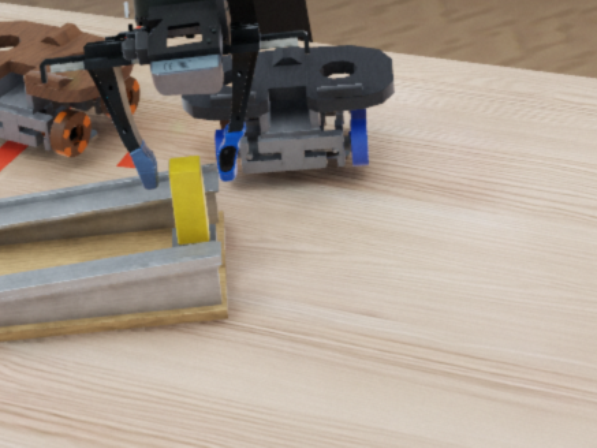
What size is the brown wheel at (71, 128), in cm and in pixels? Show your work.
Physical span ≈ 3.4 cm
Edge pixels: (71, 109), (71, 157)
Span in the image = 157 − 109 = 48 px
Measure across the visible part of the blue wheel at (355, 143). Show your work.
Physical span ≈ 3.2 cm
Edge pixels: (354, 118), (357, 166)
Span in the image = √((357 − 354)² + (166 − 118)²) = 48 px
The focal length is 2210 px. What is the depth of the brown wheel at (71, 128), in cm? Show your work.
Depth = focal length × physical span ÷ span in the image = 2210 × 3.4 ÷ 48 = 156.5 cm
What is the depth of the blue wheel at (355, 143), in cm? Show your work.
Depth = focal length × physical span ÷ span in the image = 2210 × 3.2 ÷ 48 = 147.3 cm
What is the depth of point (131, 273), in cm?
134.9
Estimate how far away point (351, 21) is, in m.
3.437
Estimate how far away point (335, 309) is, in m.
1.362
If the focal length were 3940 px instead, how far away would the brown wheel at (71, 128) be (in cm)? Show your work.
Depth = focal length × physical span ÷ span in the image = 3940 × 3.4 ÷ 48 = 279.1 cm
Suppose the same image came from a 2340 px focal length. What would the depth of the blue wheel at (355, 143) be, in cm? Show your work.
Depth = focal length × physical span ÷ span in the image = 2340 × 3.2 ÷ 48 = 156.0 cm
